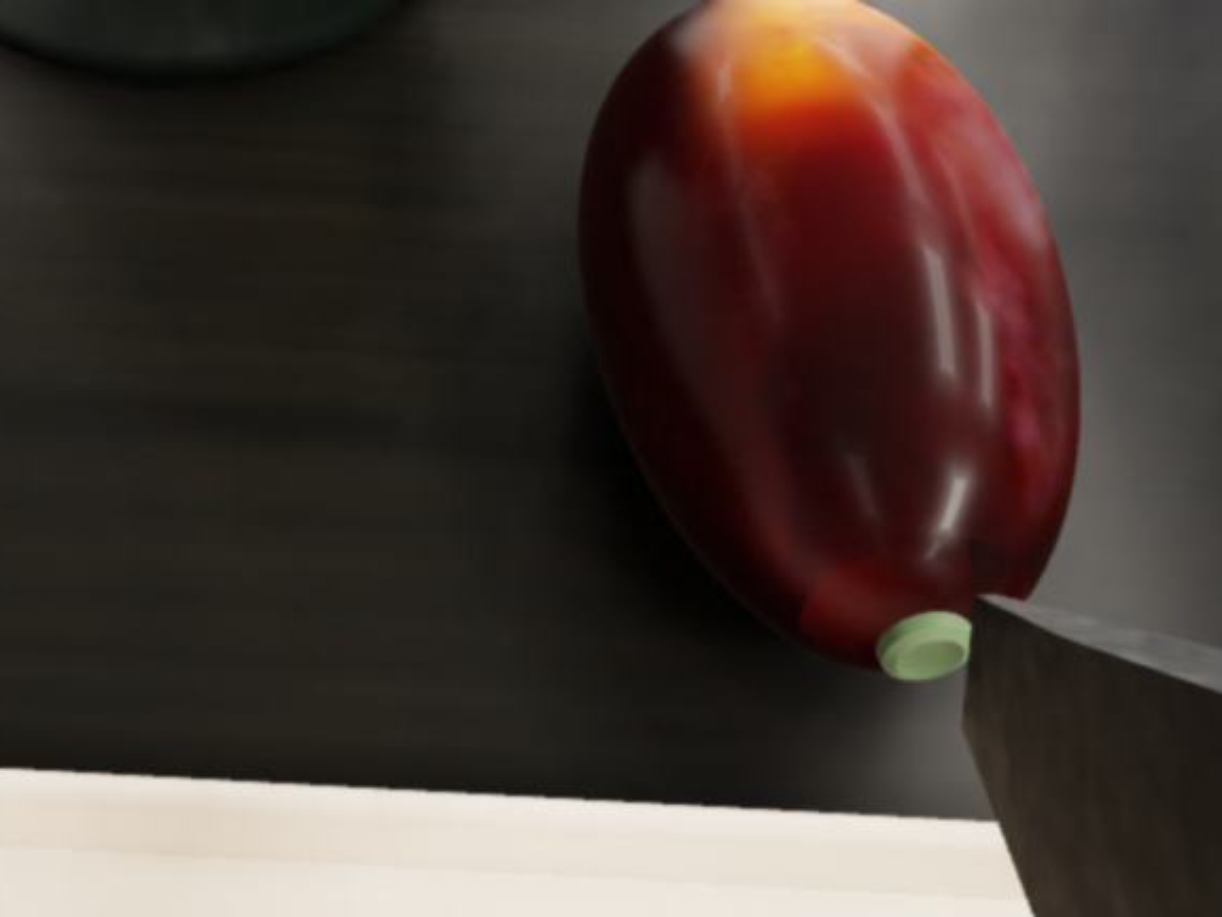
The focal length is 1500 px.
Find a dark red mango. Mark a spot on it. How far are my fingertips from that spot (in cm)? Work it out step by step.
Where the fingertips would meet: at (373, 684), depth ≈ 10.6 cm
Dark red mango: at (726, 204), depth ≈ 19.6 cm
Forward = object depth - fingertip depth = 19.6 - 10.6 = 9.0 cm
Right of the fingertips ≈ 4.1 cm
Down from the fingertips ≈ -4.9 cm
Total distance = √(forward² + right² + down²) = √(9.0² + 4.1² + (-4.9)²) = 11.0 cm
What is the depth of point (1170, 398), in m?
0.256
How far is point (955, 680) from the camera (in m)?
0.215
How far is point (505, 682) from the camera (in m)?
0.211
